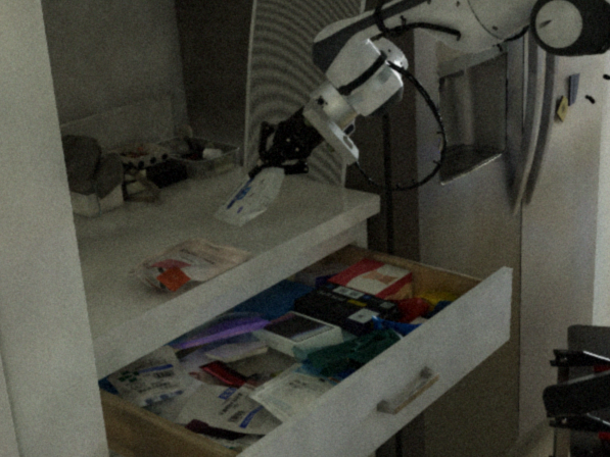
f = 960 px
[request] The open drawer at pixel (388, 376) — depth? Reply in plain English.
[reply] From the look of it, the open drawer at pixel (388, 376) is 5.2 ft from the camera.
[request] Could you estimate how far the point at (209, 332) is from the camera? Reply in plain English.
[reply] The point at (209, 332) appears at a camera distance of 5.8 ft.
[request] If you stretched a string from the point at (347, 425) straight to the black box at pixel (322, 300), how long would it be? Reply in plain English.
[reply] The black box at pixel (322, 300) lies at a distance from the point at (347, 425) of about 1.3 ft.
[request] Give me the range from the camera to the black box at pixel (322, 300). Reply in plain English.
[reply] The black box at pixel (322, 300) appears at a camera distance of 6.2 ft.
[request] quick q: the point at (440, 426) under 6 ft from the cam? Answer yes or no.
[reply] no
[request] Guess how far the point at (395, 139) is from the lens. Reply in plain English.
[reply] From where the picture was taken, the point at (395, 139) is about 6.6 ft away.
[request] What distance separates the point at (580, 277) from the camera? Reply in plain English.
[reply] The point at (580, 277) appears at a camera distance of 9.0 ft.
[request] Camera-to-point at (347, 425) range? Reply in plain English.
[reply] From the lens, the point at (347, 425) is about 5.0 ft away.
